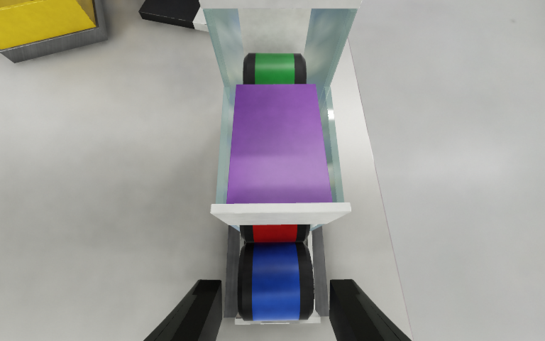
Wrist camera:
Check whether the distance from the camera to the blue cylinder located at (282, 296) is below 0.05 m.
no

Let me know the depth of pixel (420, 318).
84 cm

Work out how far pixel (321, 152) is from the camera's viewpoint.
9 cm

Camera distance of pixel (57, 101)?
20 cm

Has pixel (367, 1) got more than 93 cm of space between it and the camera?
yes

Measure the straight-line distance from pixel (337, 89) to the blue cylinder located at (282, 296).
17 cm

